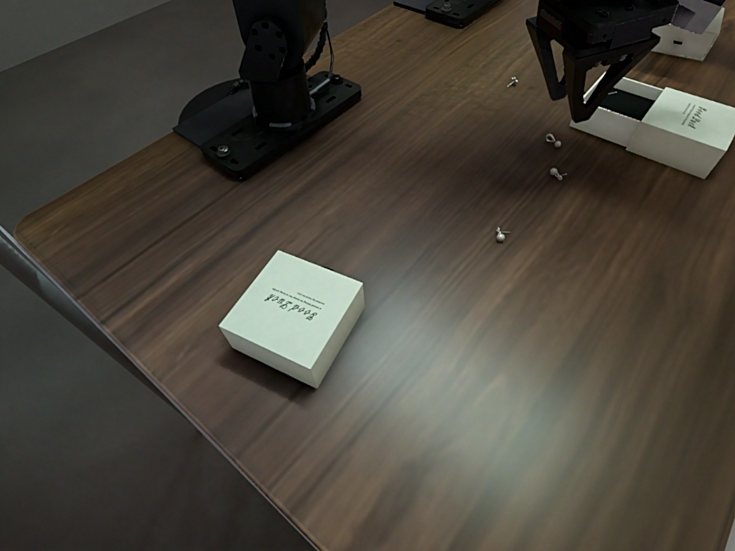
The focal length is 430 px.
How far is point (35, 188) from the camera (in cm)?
158.0
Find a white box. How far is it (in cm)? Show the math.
Pixel: (278, 304)
Endpoints: (267, 364), (317, 265)
Span in pixels = √((317 − 267)² + (364 − 265)²) = 111 px
True span ≈ 8.3 cm
Distance from the camera = focal length × true span ÷ span in pixels = 430 × 8.3 ÷ 111 = 32.2 cm
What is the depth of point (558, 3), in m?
0.33
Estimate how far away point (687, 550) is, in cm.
24.7
